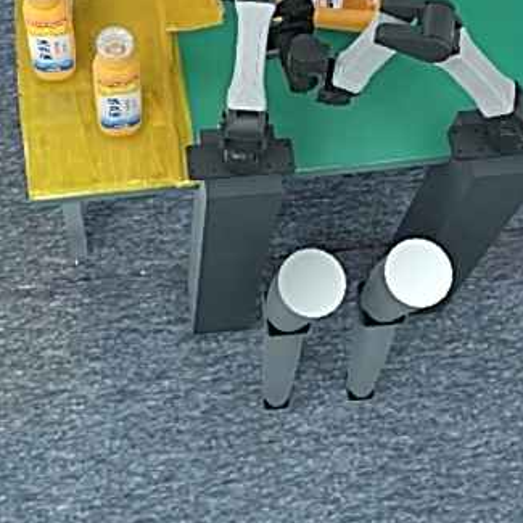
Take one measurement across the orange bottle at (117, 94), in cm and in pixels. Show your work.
True span ≈ 8.4 cm
Opposite edges: (95, 95), (141, 93)
Span in pixels = √((141 - 95)² + (95 - 93)²) = 46 px
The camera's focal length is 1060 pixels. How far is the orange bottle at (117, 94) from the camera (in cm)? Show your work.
Distance from the camera = focal length · true span / span in pixels = 1060 · 8.4 / 46 = 193.6 cm
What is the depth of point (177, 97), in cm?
210.7
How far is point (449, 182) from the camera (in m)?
2.110
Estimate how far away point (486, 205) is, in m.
2.092
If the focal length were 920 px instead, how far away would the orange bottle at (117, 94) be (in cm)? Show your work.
Distance from the camera = focal length · true span / span in pixels = 920 · 8.4 / 46 = 168.0 cm
